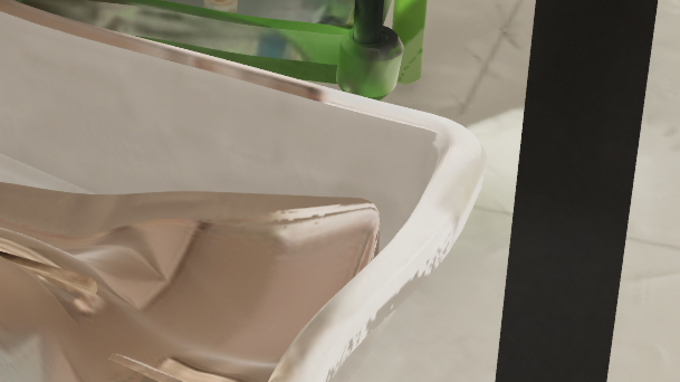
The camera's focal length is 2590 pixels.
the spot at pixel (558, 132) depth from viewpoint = 0.979 metres
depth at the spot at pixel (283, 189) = 0.914 metres
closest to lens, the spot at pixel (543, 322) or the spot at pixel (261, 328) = the spot at pixel (261, 328)
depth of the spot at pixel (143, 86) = 0.918 metres
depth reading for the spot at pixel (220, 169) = 0.923 metres
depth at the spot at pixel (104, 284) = 0.807 metres
